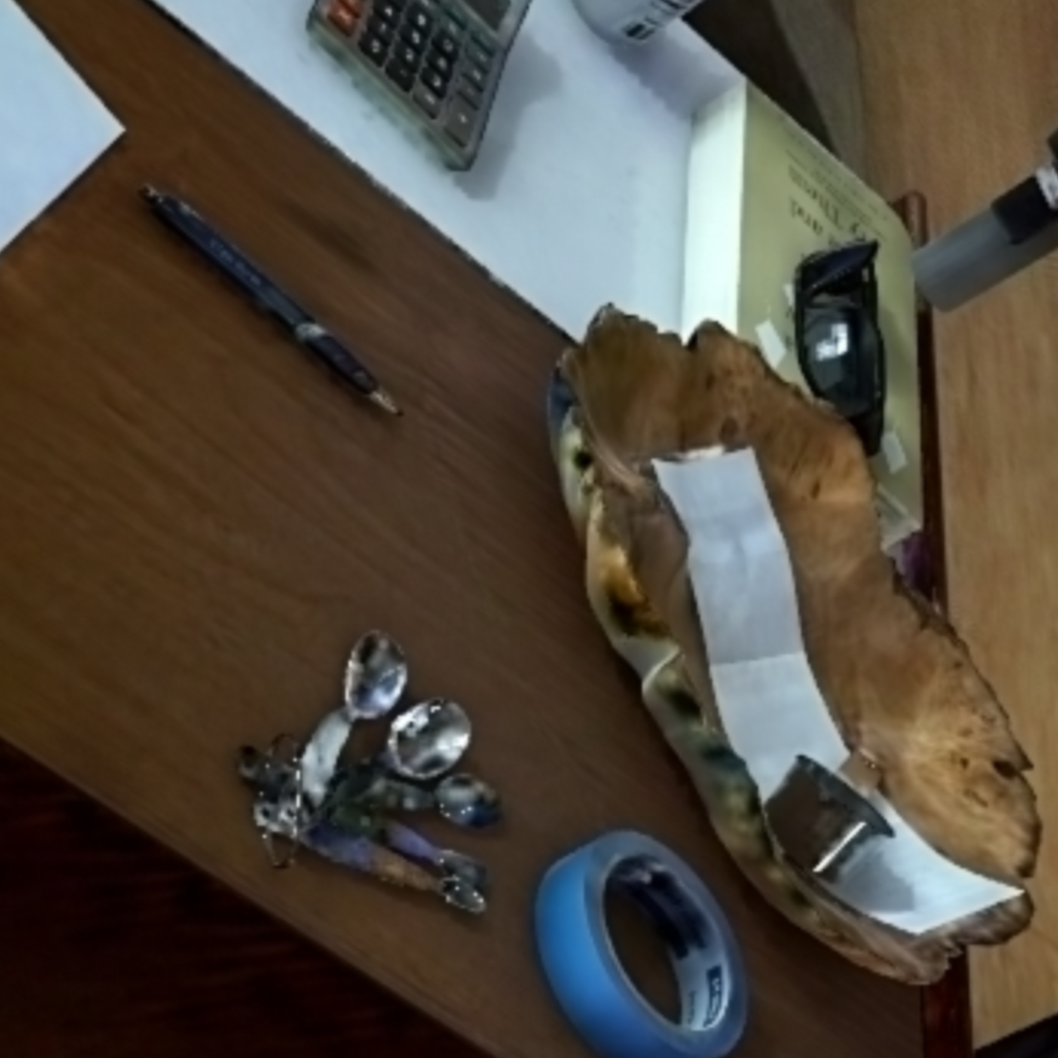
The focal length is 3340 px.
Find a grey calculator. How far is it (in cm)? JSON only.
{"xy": [423, 59], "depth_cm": 147.6}
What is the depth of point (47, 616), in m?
1.148
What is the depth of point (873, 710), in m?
1.477
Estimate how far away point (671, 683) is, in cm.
133.2
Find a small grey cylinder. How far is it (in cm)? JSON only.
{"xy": [952, 273], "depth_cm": 144.8}
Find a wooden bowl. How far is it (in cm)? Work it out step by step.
Position in the image: (876, 634)
Opposite edges: (610, 303), (955, 956)
Span in pixels = √((955 - 610)² + (956 - 303)²) = 739 px
Real span ≈ 31.0 cm
Depth = focal length × real span / span in pixels = 3340 × 31.0 / 739 = 140.1 cm
